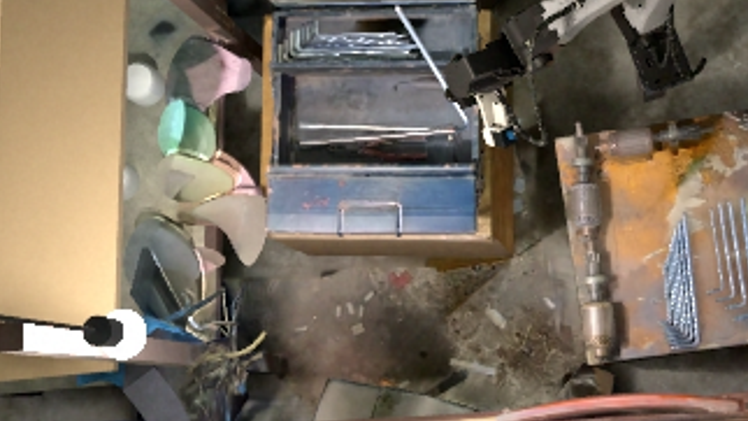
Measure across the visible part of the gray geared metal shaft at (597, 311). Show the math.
Physical size ≈ 20.8 cm
Edges: (591, 239), (602, 362)
Size in the image = sqrt((602 - 591)^2 + (362 - 239)^2) = 123 px
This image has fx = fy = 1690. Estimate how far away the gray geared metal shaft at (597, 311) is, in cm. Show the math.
Distance from the camera = focal length * physical size / size in the image = 1690 * 20.8 / 123 = 285.8 cm
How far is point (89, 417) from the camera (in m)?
3.443
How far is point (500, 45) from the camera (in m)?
2.502
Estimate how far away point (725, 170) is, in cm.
291.4
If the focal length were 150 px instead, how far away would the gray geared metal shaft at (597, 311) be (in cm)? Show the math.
Distance from the camera = focal length * physical size / size in the image = 150 * 20.8 / 123 = 25.4 cm
